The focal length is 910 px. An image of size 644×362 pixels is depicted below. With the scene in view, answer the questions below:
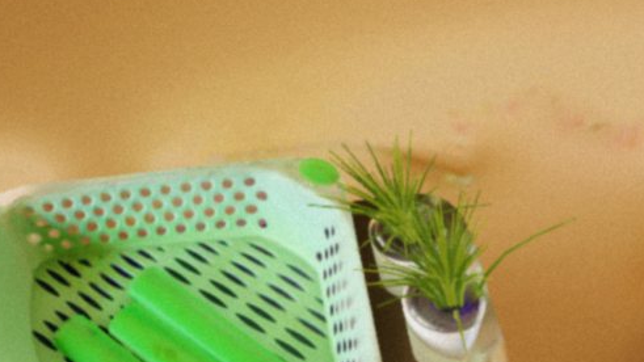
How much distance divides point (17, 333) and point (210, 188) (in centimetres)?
18.0

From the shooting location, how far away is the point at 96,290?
27.78 inches

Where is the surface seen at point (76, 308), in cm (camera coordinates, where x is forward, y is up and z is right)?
(69.5, -9.9, -19.0)

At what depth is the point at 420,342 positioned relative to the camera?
0.61 m

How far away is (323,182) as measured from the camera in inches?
27.22

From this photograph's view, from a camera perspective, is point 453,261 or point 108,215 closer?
point 453,261

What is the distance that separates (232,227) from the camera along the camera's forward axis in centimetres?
72.9

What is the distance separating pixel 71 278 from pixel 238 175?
0.516 feet

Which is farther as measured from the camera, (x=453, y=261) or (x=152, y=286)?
(x=152, y=286)

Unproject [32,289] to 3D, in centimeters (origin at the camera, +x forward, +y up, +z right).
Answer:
(71.1, -8.6, -23.0)

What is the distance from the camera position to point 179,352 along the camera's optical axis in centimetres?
63.5

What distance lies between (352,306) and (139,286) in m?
0.17

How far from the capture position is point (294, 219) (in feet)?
2.32

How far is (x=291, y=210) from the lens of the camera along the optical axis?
0.70 metres

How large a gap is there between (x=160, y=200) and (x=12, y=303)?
0.446ft

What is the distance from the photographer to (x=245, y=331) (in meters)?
0.67
